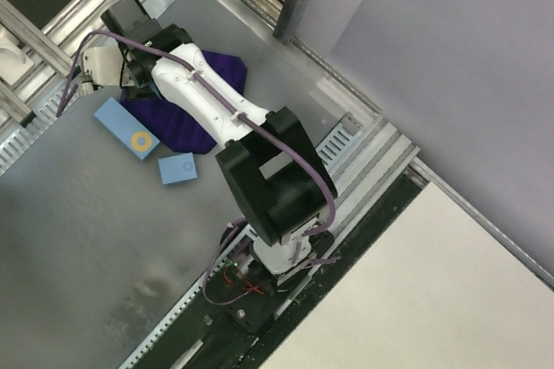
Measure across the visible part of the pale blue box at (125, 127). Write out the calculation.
Actual size: about 11.2 cm
Edges: (101, 105), (152, 152)
Size in the image = sqrt((152 - 101)^2 + (152 - 105)^2) = 69 px
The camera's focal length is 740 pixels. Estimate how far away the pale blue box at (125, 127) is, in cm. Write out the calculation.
Depth = focal length * actual size / size in the image = 740 * 11.2 / 69 = 120.1 cm
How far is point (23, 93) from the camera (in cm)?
121.7
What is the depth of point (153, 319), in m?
1.135
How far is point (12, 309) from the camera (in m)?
1.135
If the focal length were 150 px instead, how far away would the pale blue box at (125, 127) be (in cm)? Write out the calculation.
Depth = focal length * actual size / size in the image = 150 * 11.2 / 69 = 24.3 cm
